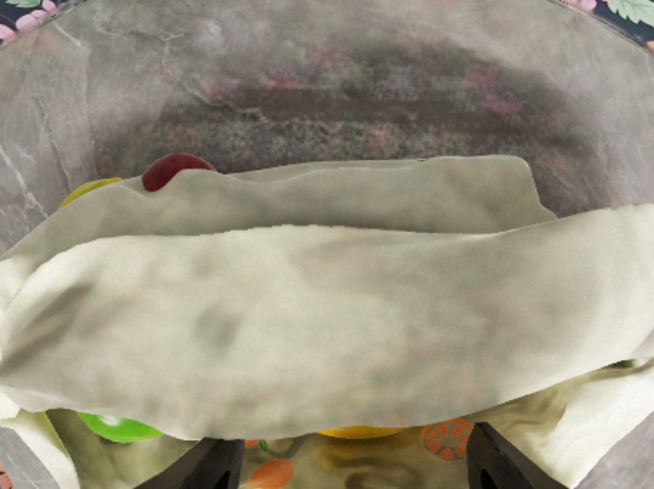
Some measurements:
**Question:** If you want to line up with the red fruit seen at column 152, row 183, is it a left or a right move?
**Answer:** Left, judging by the image.

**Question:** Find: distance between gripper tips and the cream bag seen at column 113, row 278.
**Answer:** Something like 8.7cm.

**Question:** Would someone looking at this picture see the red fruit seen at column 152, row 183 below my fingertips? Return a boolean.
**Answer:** False.

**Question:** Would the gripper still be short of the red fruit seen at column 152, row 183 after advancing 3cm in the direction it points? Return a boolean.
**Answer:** True

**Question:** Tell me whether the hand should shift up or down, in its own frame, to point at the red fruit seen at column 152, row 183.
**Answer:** Move up.

